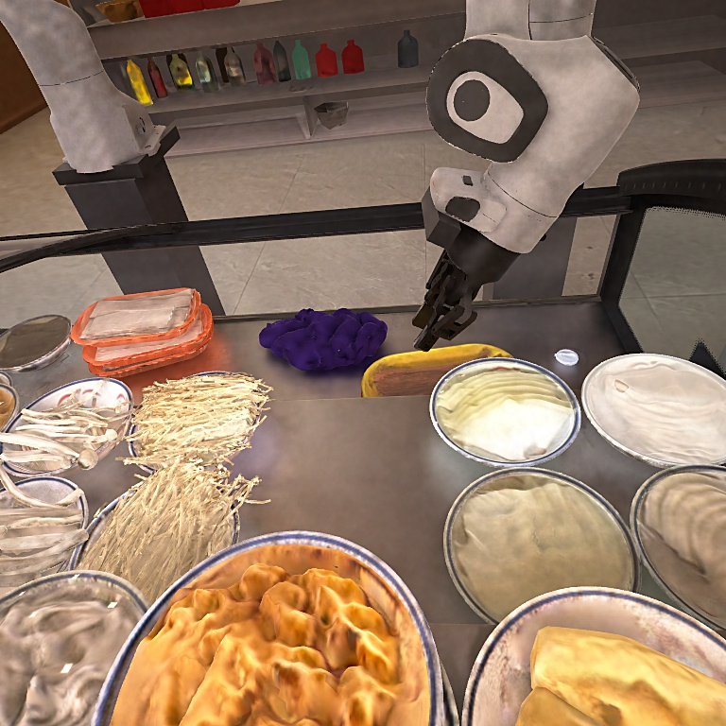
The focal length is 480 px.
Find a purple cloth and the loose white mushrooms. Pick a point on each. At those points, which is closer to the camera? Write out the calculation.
Purple cloth: pixel (337, 345), depth: about 71.1 cm
Loose white mushrooms: pixel (66, 539), depth: about 40.6 cm
Compare the depths: 40.6 < 71.1
Closer: loose white mushrooms
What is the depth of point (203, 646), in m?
0.20
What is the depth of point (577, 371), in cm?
67.3
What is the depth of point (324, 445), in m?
0.50
